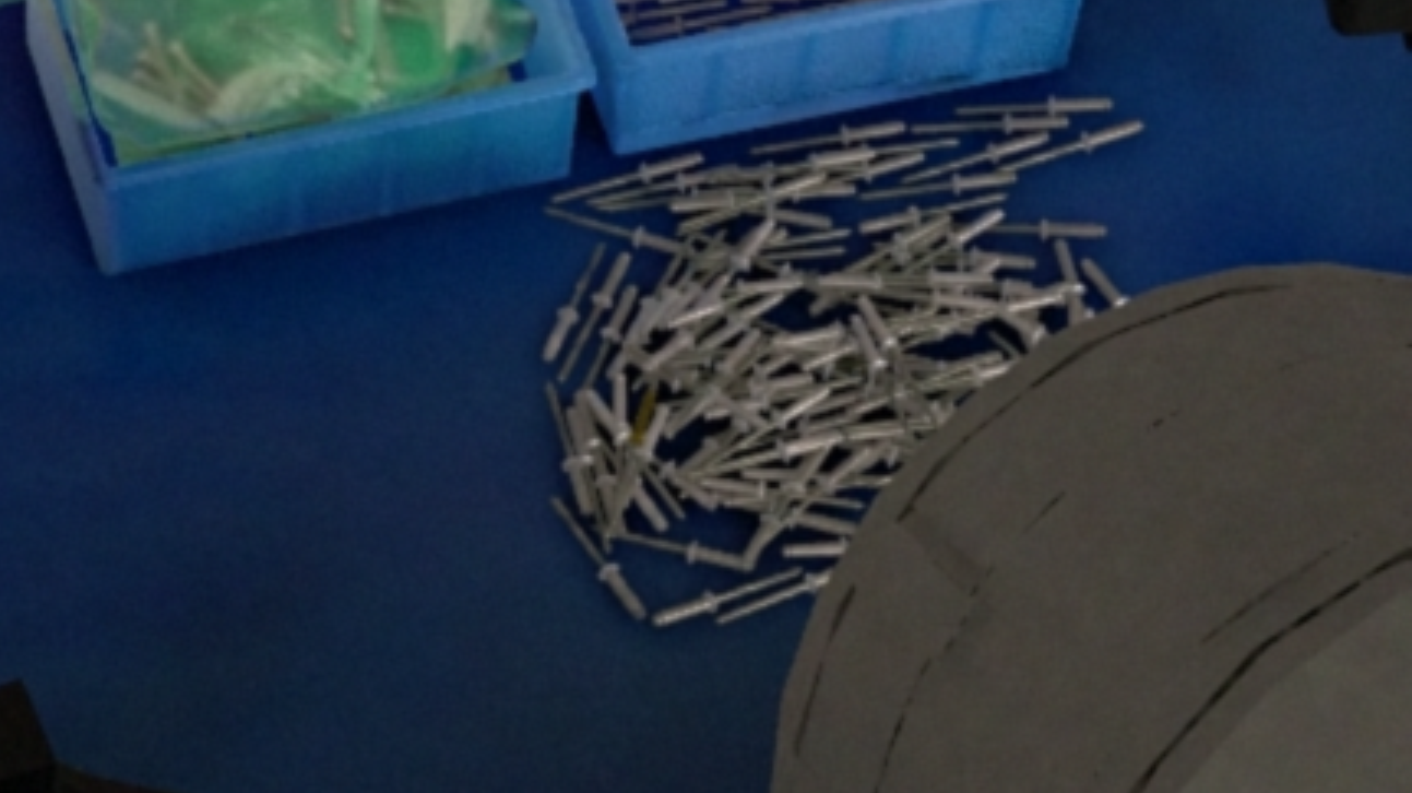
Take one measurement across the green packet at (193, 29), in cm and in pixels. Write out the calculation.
True span: about 7.1 cm
Edge pixels: (75, 49), (313, 9)
Span in pixels = sqrt((313 - 75)^2 + (49 - 9)^2) = 241 px
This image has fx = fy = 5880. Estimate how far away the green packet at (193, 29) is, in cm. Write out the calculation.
Depth = focal length * true span / span in pixels = 5880 * 7.1 / 241 = 173.2 cm
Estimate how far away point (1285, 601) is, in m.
0.633
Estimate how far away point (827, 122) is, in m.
1.709
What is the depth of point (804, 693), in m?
0.694
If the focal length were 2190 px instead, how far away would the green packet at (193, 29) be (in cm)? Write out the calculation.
Depth = focal length * true span / span in pixels = 2190 * 7.1 / 241 = 64.5 cm
